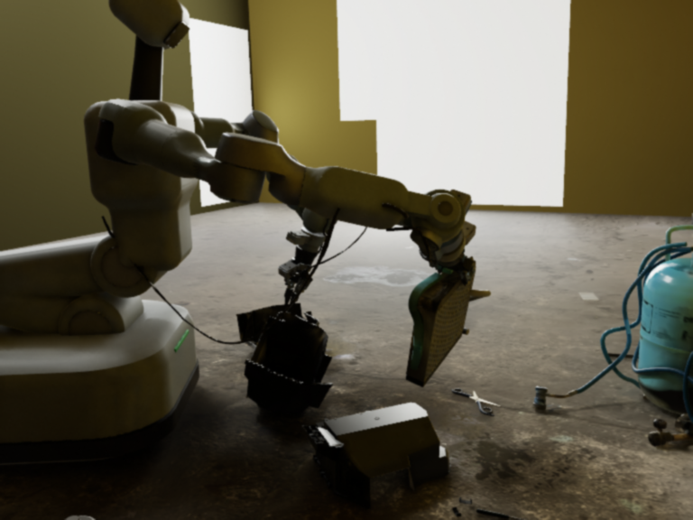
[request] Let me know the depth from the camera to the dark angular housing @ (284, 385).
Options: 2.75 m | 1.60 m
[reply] 1.60 m
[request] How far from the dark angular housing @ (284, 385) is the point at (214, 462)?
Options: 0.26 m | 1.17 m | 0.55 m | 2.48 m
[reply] 0.26 m
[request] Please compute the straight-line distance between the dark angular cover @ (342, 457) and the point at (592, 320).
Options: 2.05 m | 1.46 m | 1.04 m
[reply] 1.46 m
